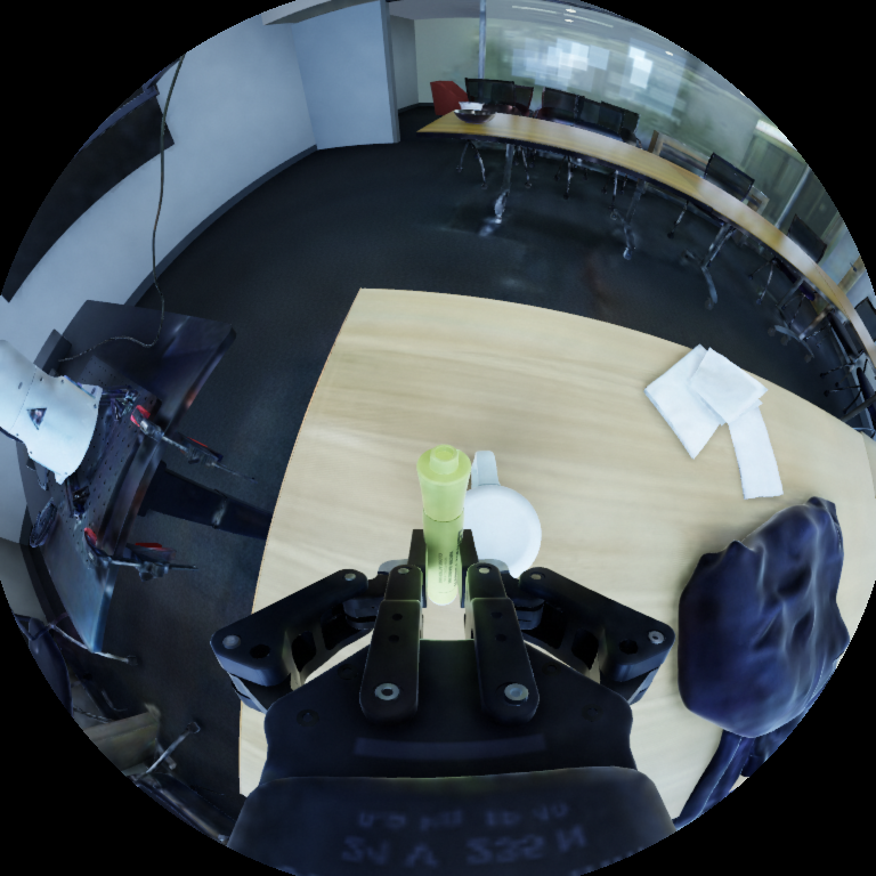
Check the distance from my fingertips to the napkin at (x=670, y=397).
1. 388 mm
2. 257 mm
1. 388 mm

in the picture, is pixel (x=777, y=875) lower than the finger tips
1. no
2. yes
2. yes

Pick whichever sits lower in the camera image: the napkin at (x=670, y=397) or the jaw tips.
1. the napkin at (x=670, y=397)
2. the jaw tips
2. the jaw tips

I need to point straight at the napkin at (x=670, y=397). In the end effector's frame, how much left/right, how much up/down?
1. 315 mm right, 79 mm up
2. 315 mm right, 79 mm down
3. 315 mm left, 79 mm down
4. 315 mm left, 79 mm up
1. 315 mm right, 79 mm up

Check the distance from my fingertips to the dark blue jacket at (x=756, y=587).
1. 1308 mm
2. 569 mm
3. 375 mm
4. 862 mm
3. 375 mm

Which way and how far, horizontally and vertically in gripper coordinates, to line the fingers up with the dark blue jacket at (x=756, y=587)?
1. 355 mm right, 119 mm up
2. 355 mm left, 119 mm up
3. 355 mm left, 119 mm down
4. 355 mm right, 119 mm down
4. 355 mm right, 119 mm down

